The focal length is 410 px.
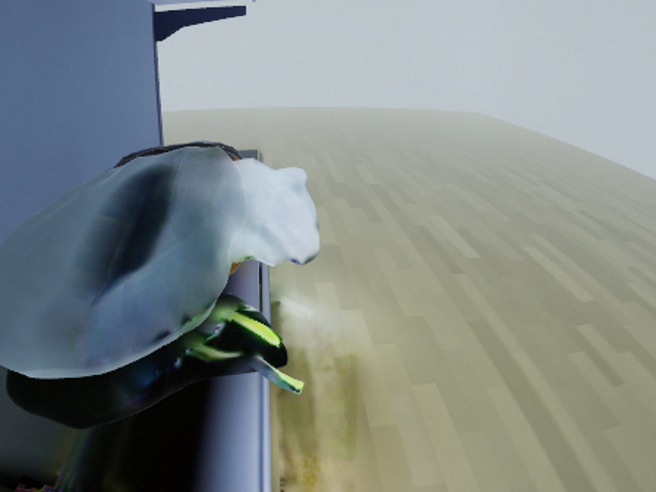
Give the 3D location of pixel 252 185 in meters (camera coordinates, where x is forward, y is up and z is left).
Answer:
(0.305, 0.046, 0.056)

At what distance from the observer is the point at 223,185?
0.29 m

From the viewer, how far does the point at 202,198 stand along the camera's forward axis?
11.24 inches

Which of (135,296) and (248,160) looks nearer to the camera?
(135,296)

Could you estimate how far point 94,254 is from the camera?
0.791ft

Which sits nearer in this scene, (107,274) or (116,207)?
(107,274)

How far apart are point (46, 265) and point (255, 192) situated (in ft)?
0.53

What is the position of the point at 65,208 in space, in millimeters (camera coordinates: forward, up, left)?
(270, 26, 200)

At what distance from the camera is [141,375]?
297 mm

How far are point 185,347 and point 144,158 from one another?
0.549 feet

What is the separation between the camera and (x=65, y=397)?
26.0 cm

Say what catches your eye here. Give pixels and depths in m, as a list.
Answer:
- translucent plastic bag [104,311]: 0.220 m

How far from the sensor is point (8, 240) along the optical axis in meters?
0.26

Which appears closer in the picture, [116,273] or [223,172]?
[116,273]

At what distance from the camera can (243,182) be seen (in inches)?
12.01

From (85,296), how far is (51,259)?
0.04m

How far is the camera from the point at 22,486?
18.4 centimetres

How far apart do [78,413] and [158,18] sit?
115.5cm
